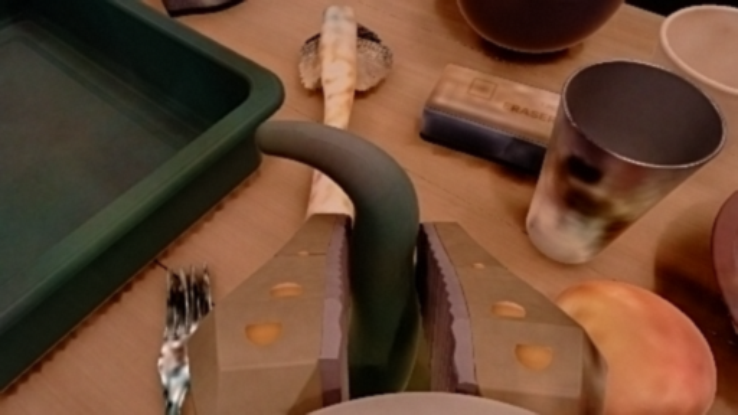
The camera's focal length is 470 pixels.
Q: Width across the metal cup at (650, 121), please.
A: 69 mm
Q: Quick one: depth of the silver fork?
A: 239 mm
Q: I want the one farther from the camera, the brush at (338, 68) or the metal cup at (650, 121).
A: the brush
